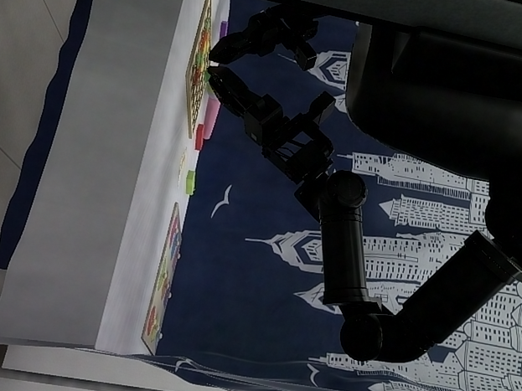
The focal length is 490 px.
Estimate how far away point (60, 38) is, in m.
2.082
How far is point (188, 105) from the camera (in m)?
0.965
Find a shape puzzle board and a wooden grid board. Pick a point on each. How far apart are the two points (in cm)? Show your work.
Shape puzzle board: at (157, 295), depth ≈ 98.2 cm
Wooden grid board: at (193, 115), depth ≈ 102.8 cm
Gap across the image ≈ 37.6 cm
Depth gap = 102.8 − 98.2 = 4.6 cm
Total distance = √(gap across the image² + depth gap²) = √(37.6² + 4.6²) = 37.9 cm
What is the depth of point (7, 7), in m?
1.632
